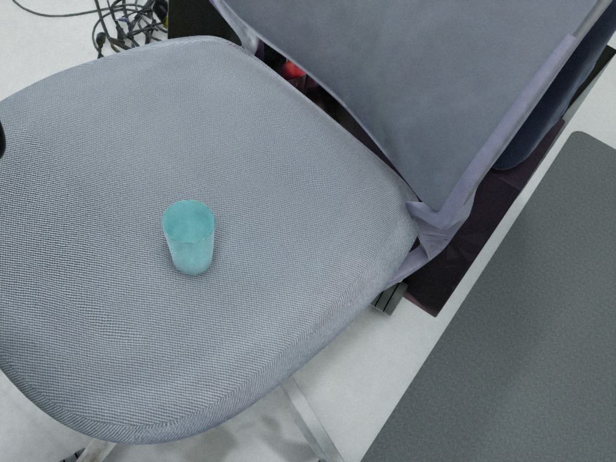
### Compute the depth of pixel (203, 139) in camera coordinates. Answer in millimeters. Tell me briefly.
Roughly 726mm.

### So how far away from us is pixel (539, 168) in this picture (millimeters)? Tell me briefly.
Its depth is about 1431mm.

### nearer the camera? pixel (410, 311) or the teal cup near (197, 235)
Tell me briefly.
Should be the teal cup near (197, 235).

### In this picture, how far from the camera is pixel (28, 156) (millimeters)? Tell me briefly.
Roughly 681mm from the viewpoint.

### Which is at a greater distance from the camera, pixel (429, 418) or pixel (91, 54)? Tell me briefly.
It's pixel (91, 54).

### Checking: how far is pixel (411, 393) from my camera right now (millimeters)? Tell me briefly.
Approximately 1094mm.

